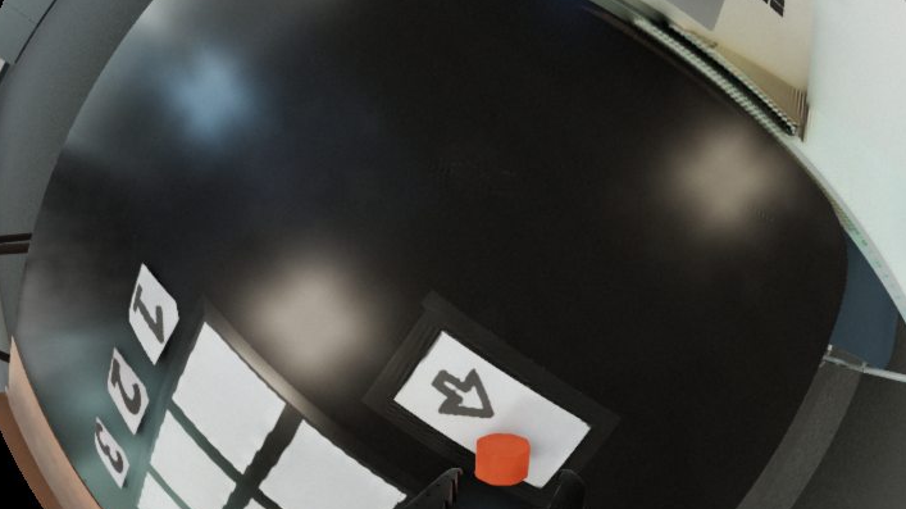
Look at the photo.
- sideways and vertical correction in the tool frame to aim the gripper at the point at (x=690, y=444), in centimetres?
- 14.1 cm to the right, then 2.1 cm down.
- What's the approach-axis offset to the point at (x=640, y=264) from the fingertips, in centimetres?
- 3.7 cm.
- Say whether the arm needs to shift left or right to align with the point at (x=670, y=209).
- Right.
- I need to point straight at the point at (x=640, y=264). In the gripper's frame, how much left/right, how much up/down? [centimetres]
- 9.4 cm to the right, then 10.8 cm up.
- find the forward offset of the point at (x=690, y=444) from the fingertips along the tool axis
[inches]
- 1.4 in.
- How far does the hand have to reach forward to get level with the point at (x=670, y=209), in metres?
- 0.037 m.
